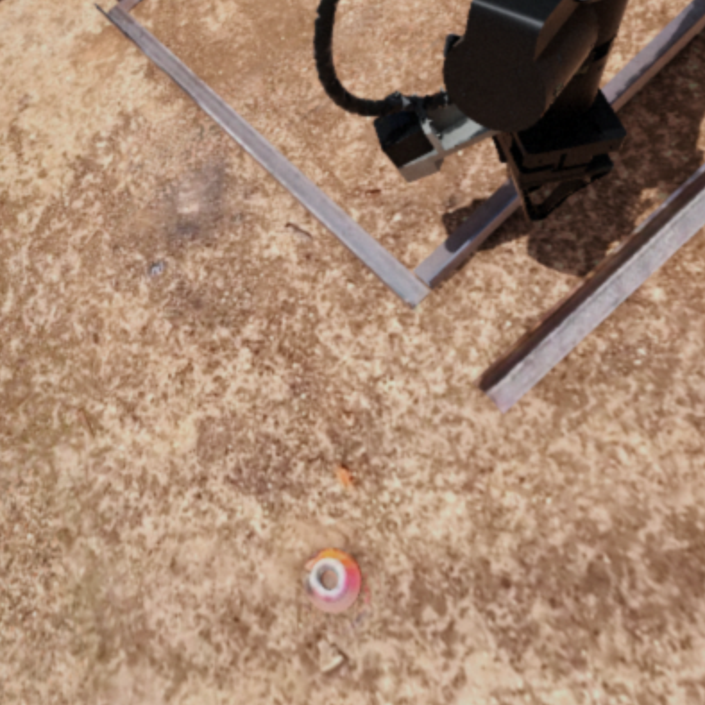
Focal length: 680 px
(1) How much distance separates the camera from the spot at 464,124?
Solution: 438 mm
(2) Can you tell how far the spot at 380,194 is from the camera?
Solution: 617 mm
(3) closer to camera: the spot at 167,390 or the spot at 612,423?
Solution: the spot at 612,423
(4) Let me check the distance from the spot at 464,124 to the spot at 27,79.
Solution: 584 mm
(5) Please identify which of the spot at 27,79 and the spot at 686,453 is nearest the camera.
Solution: the spot at 686,453
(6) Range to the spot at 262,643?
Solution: 555 mm
